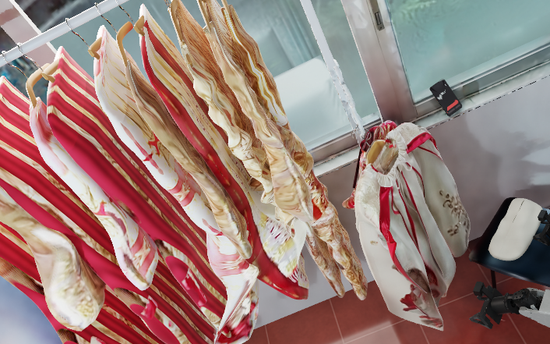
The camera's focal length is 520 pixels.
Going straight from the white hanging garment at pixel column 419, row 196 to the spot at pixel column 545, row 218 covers 0.72m.
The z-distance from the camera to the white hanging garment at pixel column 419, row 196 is 1.87m.
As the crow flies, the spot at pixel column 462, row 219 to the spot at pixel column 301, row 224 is 0.82m.
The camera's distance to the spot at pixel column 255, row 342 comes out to 2.95m.
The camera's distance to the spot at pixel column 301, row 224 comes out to 1.86m.
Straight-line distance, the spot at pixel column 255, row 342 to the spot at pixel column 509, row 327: 1.34m.
